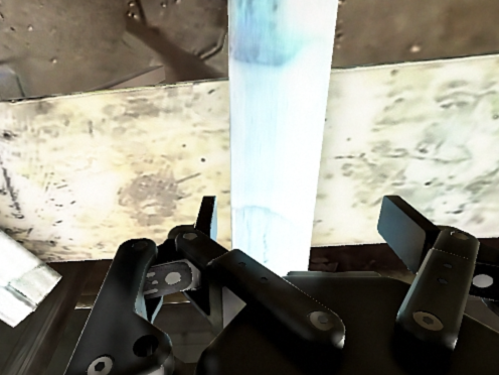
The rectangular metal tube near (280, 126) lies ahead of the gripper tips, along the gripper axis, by 8.2 centimeters.
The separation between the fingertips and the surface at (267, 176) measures 8.4 centimeters.
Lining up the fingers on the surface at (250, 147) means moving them 2.2 centimeters to the left and 0.9 centimeters up.
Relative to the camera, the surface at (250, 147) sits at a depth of 24.2 centimeters.
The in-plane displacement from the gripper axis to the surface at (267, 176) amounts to 0.6 centimeters to the left and 1.7 centimeters down.
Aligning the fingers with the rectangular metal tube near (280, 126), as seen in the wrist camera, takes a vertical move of 2.6 centimeters up.
